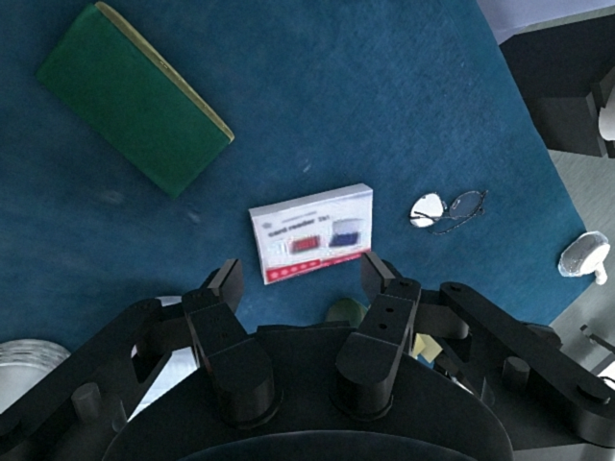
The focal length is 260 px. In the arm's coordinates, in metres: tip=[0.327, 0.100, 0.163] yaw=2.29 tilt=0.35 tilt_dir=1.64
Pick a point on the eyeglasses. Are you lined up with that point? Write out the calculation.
Eyeglasses: pixel (459, 206)
Where the gripper would land: (262, 196)
Error right in the image ≈ 0.267 m
Error up in the image ≈ -0.053 m
Image right, in the arm's axes = (cos(yaw), sin(yaw)) = (cos(2.29), sin(2.29)) = (-0.659, 0.752)
Image up, in the arm's axes = (-sin(yaw), cos(yaw)) = (-0.752, -0.659)
Move = error right * image right + error up * image up = 0.267 * (-0.659, 0.752) + (-0.053) * (-0.752, -0.659) = (-0.136, 0.236) m
Goal = tip + move = (0.327, 0.100) + (-0.136, 0.236) = (0.191, 0.336) m
Distance to move = sqrt((-0.136)^2 + 0.236^2) = 0.272 m
Lined up (within 0.02 m)? 0.272 >= 0.02, so no
